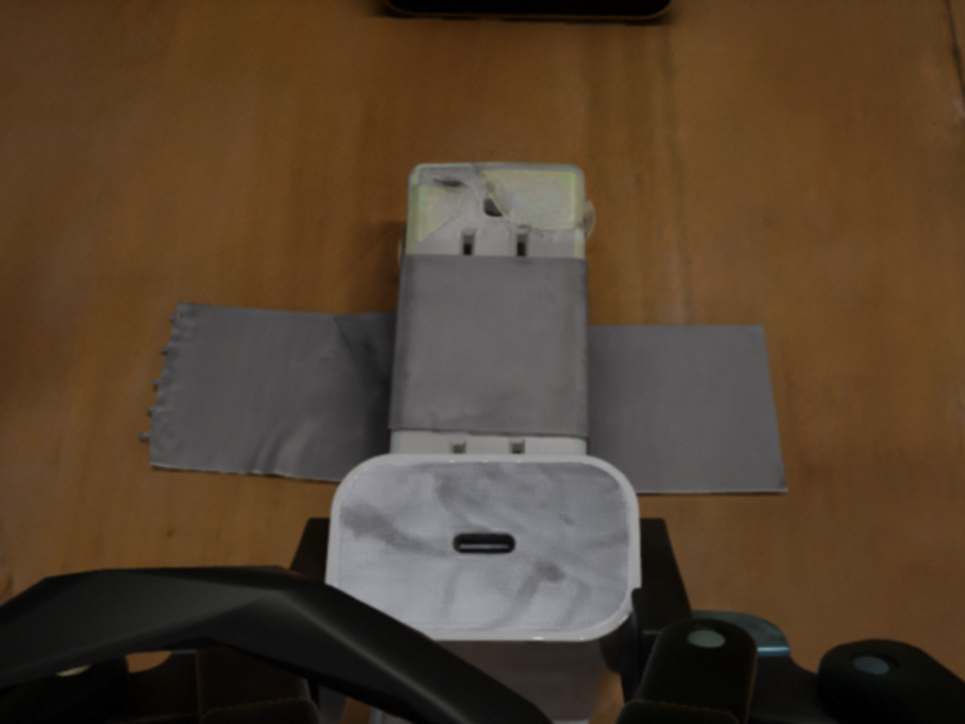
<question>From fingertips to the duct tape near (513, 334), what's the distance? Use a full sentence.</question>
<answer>The gap between the jaw tips and the duct tape near (513, 334) is about 10.3 cm.</answer>
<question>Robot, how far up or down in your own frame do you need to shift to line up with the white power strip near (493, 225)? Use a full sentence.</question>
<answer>The up/down move of the end effector in its own frame that lines it up with the white power strip near (493, 225) is 3.2 cm up.</answer>
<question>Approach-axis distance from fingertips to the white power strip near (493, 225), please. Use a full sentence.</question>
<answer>The forward distance from the fingertips along the tool axis to the white power strip near (493, 225) is 12.7 cm.</answer>
